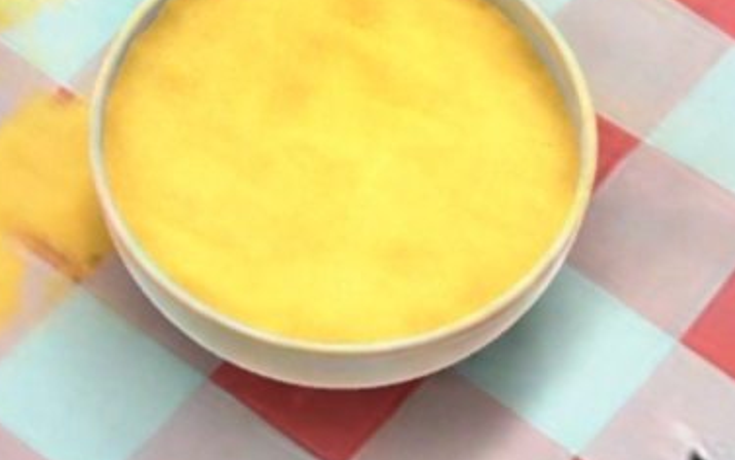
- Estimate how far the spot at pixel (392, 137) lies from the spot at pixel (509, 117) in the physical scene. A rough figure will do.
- 3 cm
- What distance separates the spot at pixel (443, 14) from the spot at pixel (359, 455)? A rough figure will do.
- 11 cm
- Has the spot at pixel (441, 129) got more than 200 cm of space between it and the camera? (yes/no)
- no
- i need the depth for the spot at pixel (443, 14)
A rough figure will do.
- 82 cm
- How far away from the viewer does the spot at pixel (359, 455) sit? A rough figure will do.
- 81 cm
